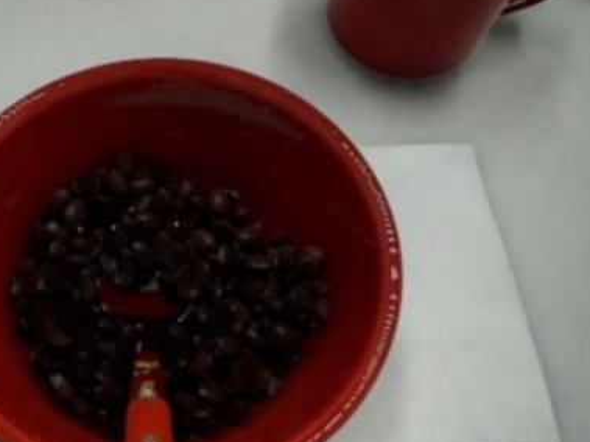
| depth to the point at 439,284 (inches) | 11.9 |
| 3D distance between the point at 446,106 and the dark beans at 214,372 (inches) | 7.2 |
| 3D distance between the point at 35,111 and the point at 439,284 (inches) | 7.1 |
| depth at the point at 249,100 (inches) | 10.4 |
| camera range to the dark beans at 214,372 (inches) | 9.9 |
